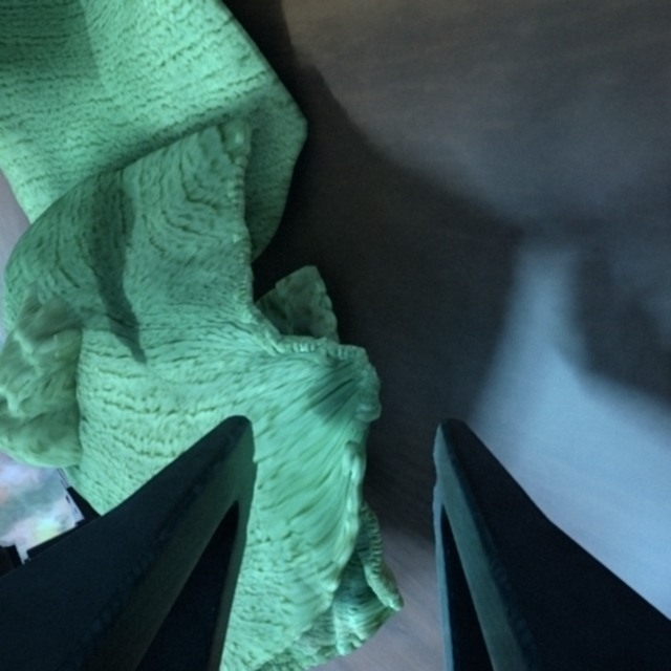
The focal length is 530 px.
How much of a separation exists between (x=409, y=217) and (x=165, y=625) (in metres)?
0.097

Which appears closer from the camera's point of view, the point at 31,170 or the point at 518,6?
the point at 518,6

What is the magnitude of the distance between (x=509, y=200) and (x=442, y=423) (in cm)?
4.7

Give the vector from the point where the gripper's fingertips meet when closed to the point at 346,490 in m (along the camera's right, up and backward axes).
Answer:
(0.000, -0.012, -0.009)

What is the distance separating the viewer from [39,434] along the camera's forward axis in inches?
6.29

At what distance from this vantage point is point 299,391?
0.110m

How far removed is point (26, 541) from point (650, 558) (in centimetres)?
143.6

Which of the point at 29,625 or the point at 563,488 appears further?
the point at 563,488

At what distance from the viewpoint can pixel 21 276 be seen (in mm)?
160

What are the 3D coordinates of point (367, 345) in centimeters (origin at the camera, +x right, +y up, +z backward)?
(0.9, -0.3, -15.4)

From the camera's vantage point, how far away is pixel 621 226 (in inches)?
3.57

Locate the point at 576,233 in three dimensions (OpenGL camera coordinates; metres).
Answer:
(0.044, 0.019, -0.097)

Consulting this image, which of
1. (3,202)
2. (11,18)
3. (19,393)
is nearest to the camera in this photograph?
(19,393)

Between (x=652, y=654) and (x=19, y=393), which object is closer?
(x=652, y=654)

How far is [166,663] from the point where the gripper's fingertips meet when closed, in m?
0.045

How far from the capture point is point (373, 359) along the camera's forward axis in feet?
0.504

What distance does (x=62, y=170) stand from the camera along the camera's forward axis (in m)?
0.179

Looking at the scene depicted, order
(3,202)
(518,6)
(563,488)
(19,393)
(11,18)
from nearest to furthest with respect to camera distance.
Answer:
(518,6)
(563,488)
(19,393)
(11,18)
(3,202)

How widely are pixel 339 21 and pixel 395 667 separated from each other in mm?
214

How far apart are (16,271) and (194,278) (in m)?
0.072

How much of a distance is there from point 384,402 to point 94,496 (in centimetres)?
10.4

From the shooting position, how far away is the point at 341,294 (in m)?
0.156

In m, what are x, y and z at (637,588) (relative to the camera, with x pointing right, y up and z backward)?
(0.063, -0.053, -0.109)

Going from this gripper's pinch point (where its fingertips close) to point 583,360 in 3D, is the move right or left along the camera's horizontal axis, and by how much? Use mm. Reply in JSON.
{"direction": "right", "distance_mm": 47}

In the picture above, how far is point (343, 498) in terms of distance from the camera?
0.366 ft

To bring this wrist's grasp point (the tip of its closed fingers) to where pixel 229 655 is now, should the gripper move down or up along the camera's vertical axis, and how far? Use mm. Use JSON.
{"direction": "down", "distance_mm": 82}

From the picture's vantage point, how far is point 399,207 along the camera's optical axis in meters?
0.128
